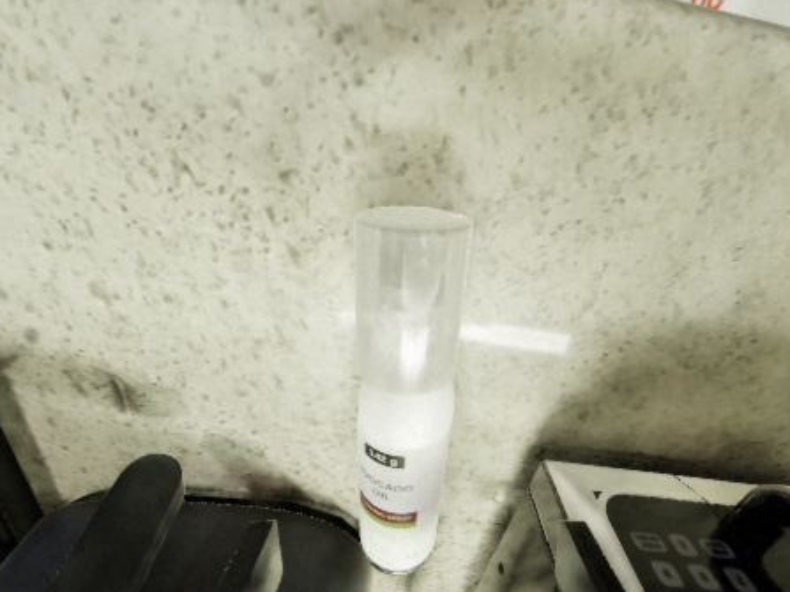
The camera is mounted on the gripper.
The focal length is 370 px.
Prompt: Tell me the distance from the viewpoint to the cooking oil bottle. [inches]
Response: 6.9 inches

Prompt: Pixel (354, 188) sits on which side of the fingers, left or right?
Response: left

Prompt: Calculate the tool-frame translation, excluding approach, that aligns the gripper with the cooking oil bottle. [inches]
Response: left: 0.1 inches; up: 0.4 inches

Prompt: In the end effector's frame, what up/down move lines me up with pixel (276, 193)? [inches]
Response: up: 4.4 inches

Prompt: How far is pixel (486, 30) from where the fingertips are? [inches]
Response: 7.4 inches

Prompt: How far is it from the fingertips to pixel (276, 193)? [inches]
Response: 6.1 inches

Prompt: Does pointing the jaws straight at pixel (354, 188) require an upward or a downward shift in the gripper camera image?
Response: up

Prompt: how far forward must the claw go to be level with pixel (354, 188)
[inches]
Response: 3.3 inches

